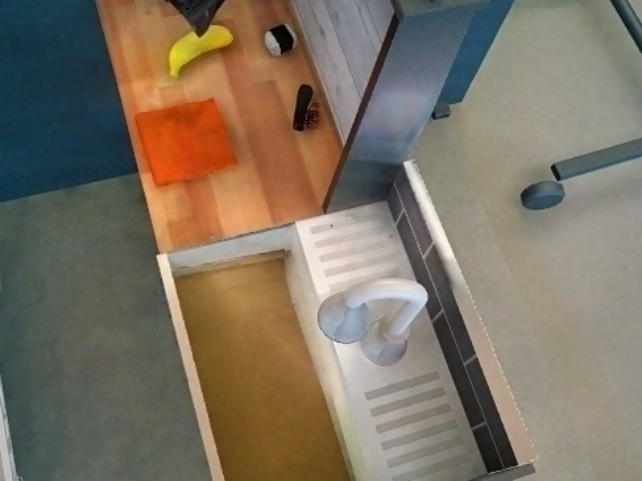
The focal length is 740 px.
Q1. How far is the small dark brush @ (x=302, y=110) from me, looking through this camera? Round it. Don't use digits.
A1. ninety-four centimetres

Q2. Depth reading at the spot at (x=178, y=44)? Round it. Don't use digits.
A2. ninety-six centimetres

Q3. Distance between the folded orange cloth @ (x=185, y=139) and the small dark brush @ (x=302, y=110) please
Round it. Don't use digits.
A3. fifteen centimetres

Q4. Next, the distance between the spot at (x=342, y=102) and the spot at (x=199, y=370). Round it. Don't use digits.
A4. thirty-eight centimetres

Q5. From this vantage point, how far off is the spot at (x=323, y=164)? Round it. Don't use digits.
A5. ninety-four centimetres

